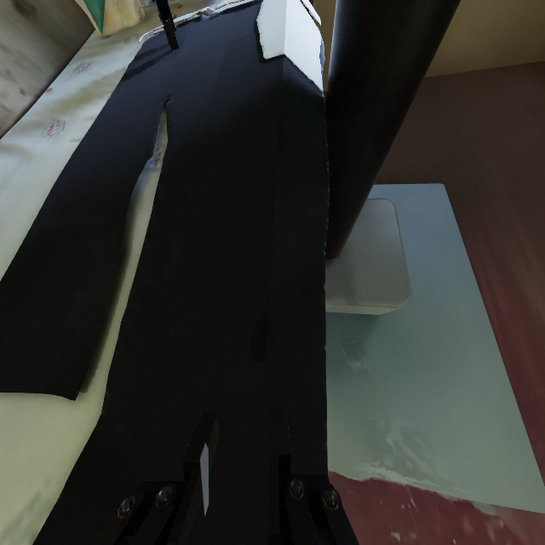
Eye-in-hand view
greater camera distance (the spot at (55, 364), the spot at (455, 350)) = spot at (455, 350)
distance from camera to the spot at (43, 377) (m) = 0.151
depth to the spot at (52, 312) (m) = 0.172
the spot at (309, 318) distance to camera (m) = 0.166
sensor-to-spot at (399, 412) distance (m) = 0.704
